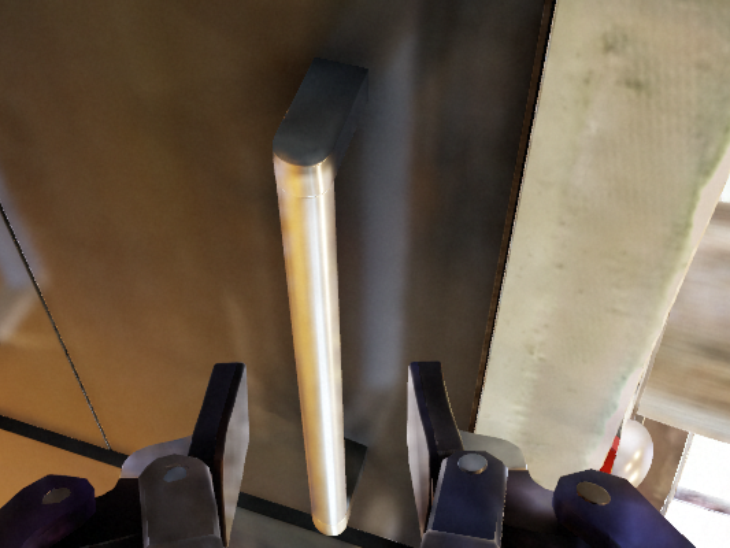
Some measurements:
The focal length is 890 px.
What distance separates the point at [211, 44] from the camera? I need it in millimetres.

198 mm

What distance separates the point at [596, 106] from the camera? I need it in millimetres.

155 mm

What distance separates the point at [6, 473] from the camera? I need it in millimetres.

455 mm

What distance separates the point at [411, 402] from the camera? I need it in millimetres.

189 mm

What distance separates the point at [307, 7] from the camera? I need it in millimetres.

182 mm

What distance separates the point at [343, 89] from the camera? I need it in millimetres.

182 mm

